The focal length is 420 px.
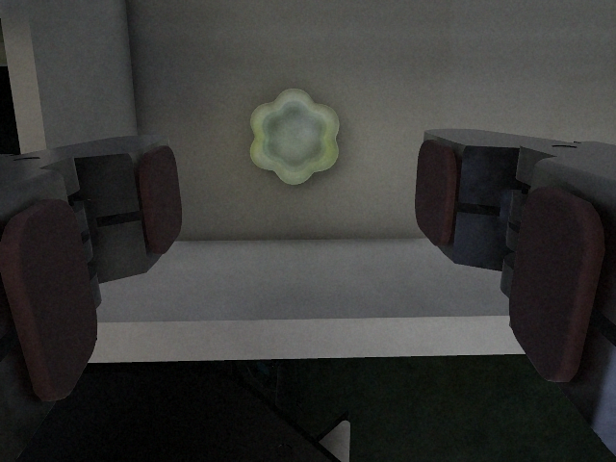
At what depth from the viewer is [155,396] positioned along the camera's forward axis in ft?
1.048

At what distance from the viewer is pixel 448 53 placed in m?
0.251

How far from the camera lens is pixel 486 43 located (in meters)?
0.251

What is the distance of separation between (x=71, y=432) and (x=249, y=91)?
29.2 cm

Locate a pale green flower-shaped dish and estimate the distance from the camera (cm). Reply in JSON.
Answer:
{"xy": [283, 143], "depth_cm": 24.5}

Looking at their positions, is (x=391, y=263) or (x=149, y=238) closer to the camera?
(x=149, y=238)

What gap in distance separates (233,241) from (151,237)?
15.6 centimetres

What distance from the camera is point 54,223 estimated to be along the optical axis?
2.56 inches

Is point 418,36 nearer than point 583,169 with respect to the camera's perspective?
No

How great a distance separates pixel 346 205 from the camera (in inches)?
10.60

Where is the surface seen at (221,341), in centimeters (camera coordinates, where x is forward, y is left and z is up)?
(15.4, 3.2, -4.1)

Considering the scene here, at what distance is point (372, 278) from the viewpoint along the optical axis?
0.647 feet

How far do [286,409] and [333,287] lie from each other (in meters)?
0.228

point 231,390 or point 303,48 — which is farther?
point 231,390

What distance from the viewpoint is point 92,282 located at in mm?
98

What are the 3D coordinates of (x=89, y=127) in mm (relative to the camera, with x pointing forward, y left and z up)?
(196, 102, 49)

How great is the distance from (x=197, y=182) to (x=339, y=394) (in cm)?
45.8

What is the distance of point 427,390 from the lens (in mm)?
617
